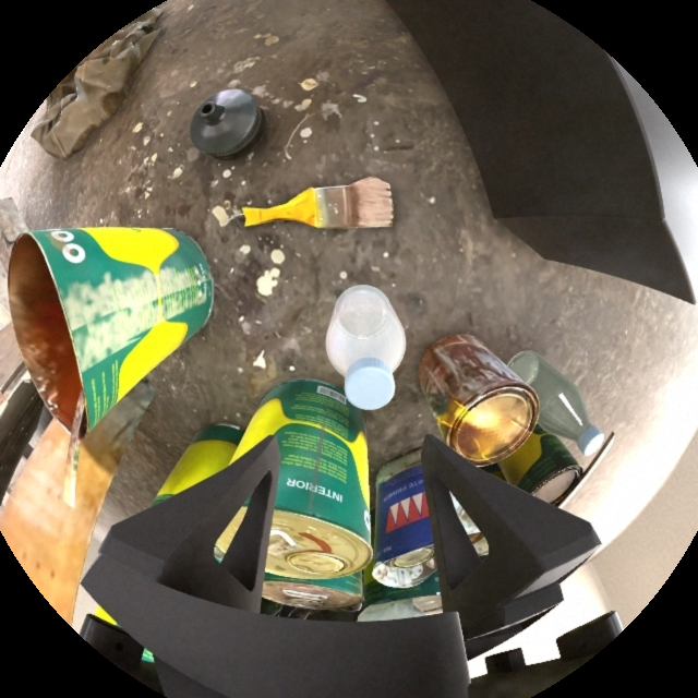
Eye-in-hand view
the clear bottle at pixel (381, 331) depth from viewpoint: 0.196 metres
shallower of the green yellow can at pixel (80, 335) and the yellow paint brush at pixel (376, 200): the green yellow can
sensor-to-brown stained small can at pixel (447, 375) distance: 0.270 metres
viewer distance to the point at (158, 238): 0.225 metres
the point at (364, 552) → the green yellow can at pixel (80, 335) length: 0.298 metres
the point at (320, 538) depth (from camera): 0.195 metres
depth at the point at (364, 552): 0.206 metres
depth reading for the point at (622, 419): 0.399 metres
